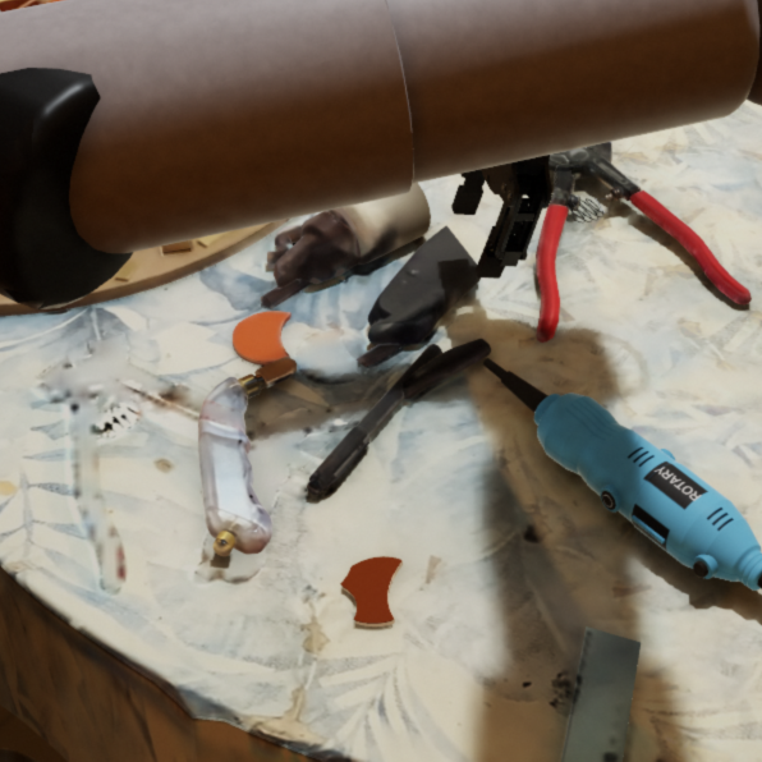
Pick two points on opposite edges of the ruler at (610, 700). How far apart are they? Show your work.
True size ~ 3.0 cm
Edge pixels: (574, 694), (631, 704)
Apparent size = sqrt((631 - 574)**2 + (704 - 694)**2) = 58 px
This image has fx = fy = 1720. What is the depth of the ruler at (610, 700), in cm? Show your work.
Distance = focal length * true size / apparent size = 1720 * 3.0 / 58 = 89.0 cm
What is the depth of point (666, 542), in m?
0.966
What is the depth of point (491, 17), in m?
0.573
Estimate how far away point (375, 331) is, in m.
1.118
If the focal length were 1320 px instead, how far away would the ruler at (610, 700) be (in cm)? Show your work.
Distance = focal length * true size / apparent size = 1320 * 3.0 / 58 = 68.3 cm
